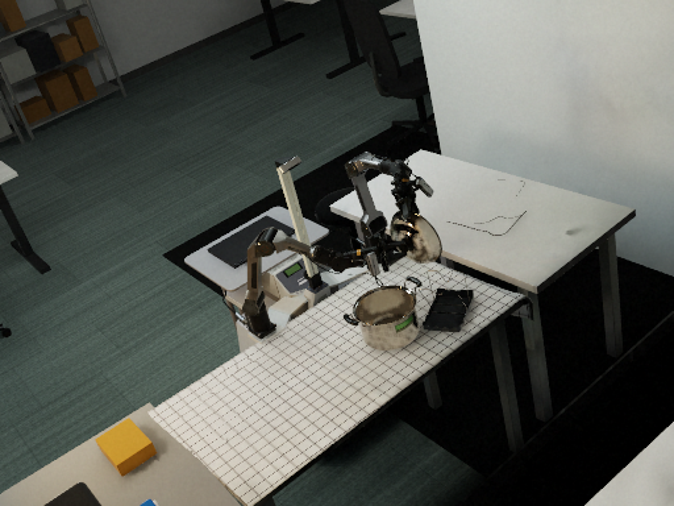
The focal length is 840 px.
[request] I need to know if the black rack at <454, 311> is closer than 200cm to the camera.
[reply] no
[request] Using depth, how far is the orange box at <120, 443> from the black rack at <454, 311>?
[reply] Roughly 122cm in a straight line.
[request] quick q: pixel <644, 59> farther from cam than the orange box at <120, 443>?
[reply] yes
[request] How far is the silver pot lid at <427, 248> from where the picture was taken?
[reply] 281cm.
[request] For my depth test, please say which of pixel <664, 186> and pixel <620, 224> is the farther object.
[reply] Pixel <664, 186> lies farther out.
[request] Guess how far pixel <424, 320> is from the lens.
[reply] Somewhere near 296cm.
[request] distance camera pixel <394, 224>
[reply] The depth is 286cm.
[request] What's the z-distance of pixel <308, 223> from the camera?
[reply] That's 365cm.
